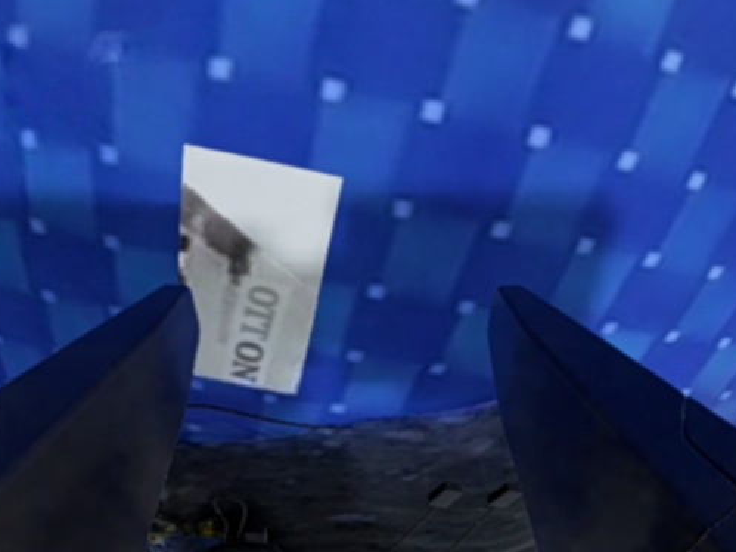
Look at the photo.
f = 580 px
Which is more close to camera, the surface at <167, 422> or the surface at <177, 453>?
Answer:
the surface at <167, 422>
If you measured straight from the surface at <177, 453> to the surface at <167, 422> with a ruler, what would you get, in inches?
Answer:
about 4.8 inches
Of the surface at <519, 369> and the surface at <472, 537>, which has the smaller depth?
Answer:
the surface at <519, 369>
